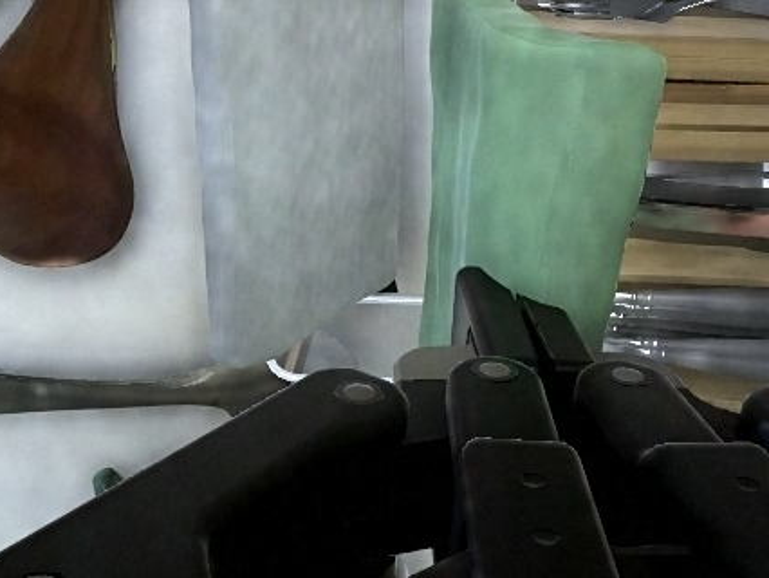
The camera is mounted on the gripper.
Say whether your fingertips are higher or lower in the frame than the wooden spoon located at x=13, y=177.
The fingertips are lower in the frame.
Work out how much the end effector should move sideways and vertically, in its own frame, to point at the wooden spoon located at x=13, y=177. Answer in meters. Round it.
Go 0.13 meters to the left and 0.02 meters down.
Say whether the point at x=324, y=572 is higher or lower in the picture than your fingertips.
In the picture, the point at x=324, y=572 appears lower than the fingertips.
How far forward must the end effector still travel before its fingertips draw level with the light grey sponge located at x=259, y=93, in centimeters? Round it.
8 centimeters forward.
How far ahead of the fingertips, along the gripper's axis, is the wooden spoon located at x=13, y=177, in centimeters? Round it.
Approximately 15 centimeters.
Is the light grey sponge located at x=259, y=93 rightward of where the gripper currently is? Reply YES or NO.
NO
